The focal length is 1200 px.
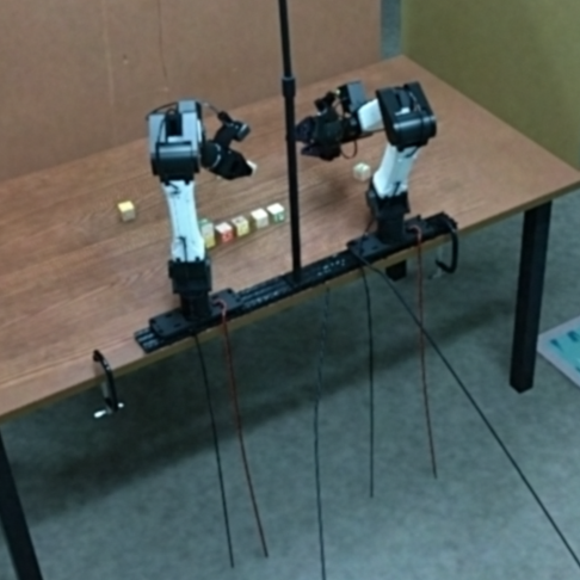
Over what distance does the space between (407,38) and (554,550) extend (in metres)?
1.50

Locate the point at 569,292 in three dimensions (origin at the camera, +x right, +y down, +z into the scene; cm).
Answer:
(88.9, 0.9, 376.9)

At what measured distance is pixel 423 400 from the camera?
11.203 feet

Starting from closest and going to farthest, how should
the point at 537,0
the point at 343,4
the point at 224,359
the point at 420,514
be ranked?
1. the point at 537,0
2. the point at 420,514
3. the point at 343,4
4. the point at 224,359

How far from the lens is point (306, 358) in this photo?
11.767 feet

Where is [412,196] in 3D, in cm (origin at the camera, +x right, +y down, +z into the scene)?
(29.9, -22.9, 292.4)

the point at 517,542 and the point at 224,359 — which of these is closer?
the point at 517,542

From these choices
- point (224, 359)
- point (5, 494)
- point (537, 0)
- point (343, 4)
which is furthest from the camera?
point (224, 359)

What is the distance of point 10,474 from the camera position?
256.8 centimetres

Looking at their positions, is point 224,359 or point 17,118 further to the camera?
point 224,359

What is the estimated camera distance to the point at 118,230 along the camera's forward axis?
112.96 inches

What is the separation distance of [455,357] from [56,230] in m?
1.29

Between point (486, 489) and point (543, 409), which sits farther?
point (543, 409)

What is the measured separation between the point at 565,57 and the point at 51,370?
4.627ft

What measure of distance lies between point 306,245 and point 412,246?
246 millimetres

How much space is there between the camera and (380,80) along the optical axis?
3396mm

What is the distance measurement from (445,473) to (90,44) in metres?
1.43

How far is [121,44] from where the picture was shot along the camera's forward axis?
3.03 m

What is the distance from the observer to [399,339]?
363.3 cm

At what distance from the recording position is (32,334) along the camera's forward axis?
101.46 inches

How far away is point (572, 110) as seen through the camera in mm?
2911

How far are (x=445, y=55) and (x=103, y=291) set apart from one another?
4.071 feet

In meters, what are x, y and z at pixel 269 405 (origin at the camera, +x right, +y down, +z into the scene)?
(-0.060, 0.331, 3.434)
